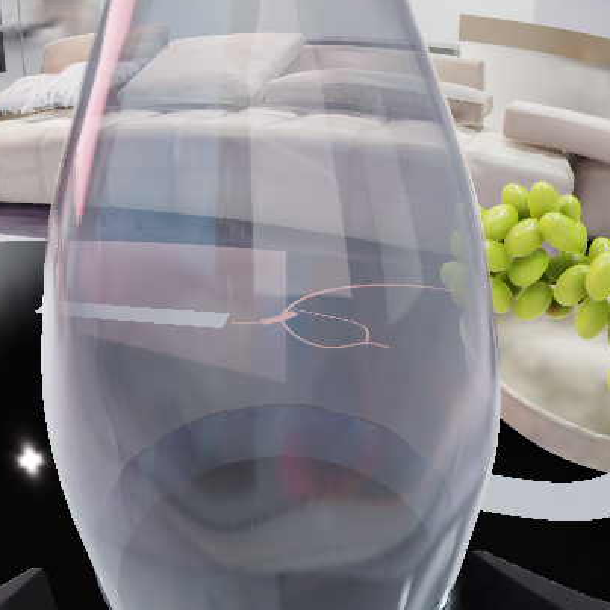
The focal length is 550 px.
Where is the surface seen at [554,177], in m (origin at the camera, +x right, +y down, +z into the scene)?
(0.598, -0.320, 1.225)

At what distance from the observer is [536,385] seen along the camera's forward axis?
338mm

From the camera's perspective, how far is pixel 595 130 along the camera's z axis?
4.051 feet

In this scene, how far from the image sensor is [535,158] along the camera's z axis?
1.258m

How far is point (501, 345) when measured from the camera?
37.9cm

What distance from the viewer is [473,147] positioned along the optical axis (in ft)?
4.293

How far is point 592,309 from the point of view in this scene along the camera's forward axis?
308 mm

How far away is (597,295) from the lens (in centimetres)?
29.4

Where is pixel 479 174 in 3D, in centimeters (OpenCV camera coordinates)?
(42.4, -32.5, 129.0)

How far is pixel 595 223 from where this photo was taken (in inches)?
55.33

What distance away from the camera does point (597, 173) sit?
4.438 ft
